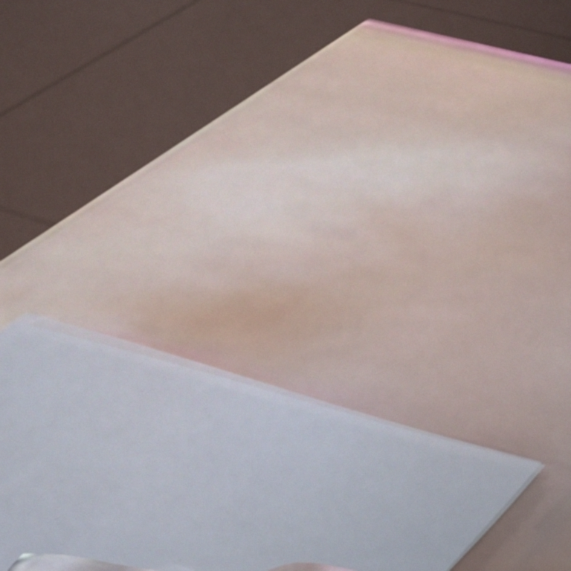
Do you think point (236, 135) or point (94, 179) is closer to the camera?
point (236, 135)

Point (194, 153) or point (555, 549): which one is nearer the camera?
point (555, 549)

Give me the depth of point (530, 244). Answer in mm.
627 mm

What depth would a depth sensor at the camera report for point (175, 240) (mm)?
634 mm

